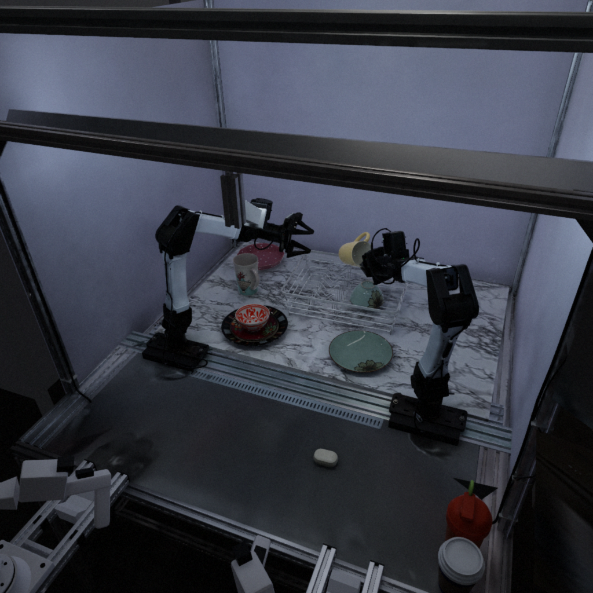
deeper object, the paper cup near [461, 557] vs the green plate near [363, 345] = green plate
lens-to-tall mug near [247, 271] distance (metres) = 1.82
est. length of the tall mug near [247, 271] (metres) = 0.16
